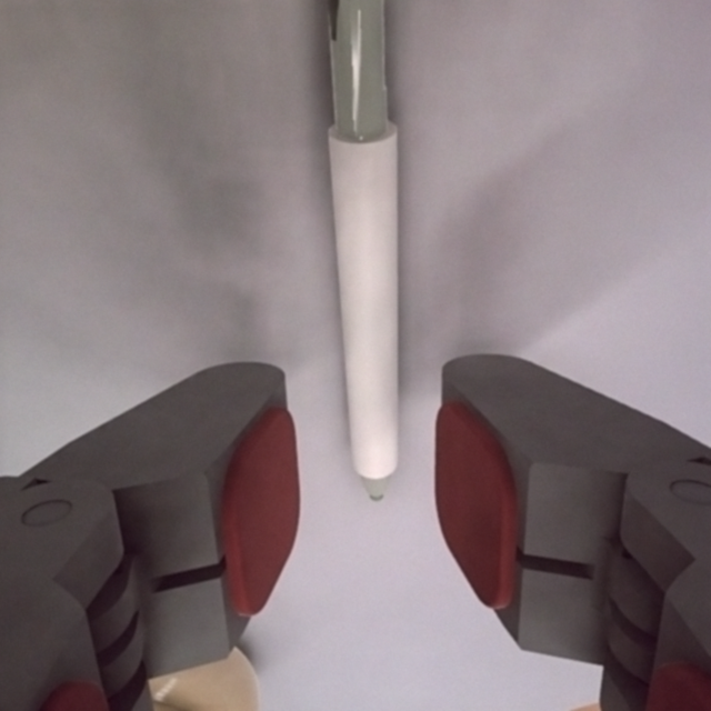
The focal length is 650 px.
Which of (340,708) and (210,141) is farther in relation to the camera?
(340,708)

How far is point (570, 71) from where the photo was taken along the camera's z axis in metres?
0.117

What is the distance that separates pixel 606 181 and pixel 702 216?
0.078ft

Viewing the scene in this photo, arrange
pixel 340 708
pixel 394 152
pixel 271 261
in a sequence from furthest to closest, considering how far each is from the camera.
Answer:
pixel 340 708 > pixel 271 261 > pixel 394 152

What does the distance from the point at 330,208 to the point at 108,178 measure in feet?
0.147

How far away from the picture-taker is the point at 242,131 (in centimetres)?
12.3

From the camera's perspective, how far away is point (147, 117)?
12.1 cm

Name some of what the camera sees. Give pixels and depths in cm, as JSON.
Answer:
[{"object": "white marker pen", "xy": [370, 229], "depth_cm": 12.3}]

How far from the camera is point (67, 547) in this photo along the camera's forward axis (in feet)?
0.244

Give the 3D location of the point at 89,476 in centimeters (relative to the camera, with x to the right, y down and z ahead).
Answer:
(-3.8, 1.7, 9.2)

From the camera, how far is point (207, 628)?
101 mm

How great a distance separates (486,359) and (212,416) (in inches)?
2.19

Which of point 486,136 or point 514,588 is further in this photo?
point 486,136

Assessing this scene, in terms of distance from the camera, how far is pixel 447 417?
0.383ft

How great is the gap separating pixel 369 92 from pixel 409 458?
109 millimetres

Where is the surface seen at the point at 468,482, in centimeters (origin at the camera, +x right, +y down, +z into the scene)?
(1.9, 2.2, 11.0)

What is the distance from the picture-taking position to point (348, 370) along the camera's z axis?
0.152 metres

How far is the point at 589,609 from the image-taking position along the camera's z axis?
9.7cm
